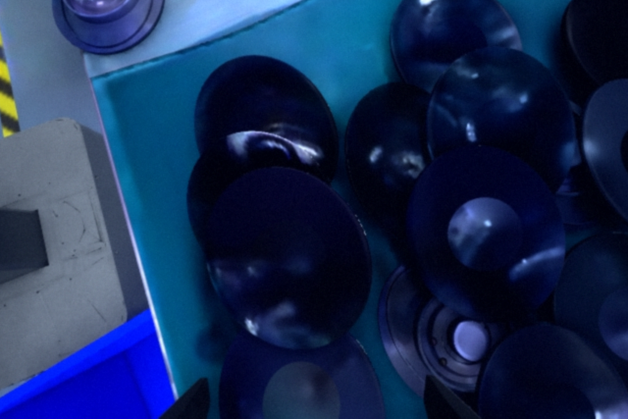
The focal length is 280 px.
Move the end effector until it points at the point at [95, 60] — how far in each direction, sideways and vertical? -> Left 5.2 inches and up 5.6 inches
How far is it from the fingertips to the point at [185, 268]? -> 3.3 inches
gripper to the point at [622, 21] move?? left right up down fwd back -> Right 6.7 inches, up 6.3 inches and forward 3.1 inches
